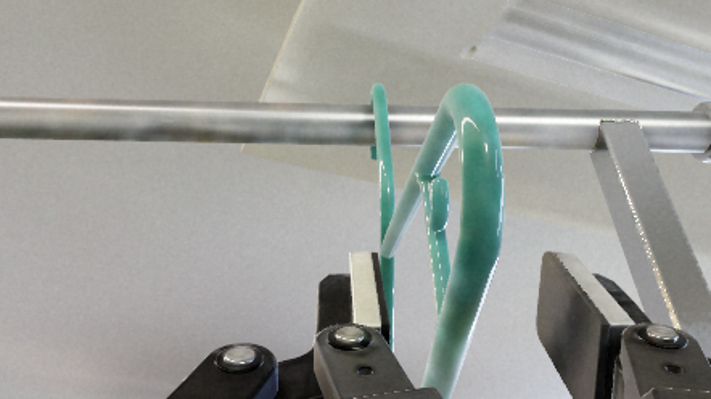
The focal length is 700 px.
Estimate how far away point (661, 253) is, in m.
0.358
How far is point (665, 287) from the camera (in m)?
0.345
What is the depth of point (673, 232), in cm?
36.7
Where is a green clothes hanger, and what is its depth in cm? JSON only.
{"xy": [475, 242], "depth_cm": 13.8}
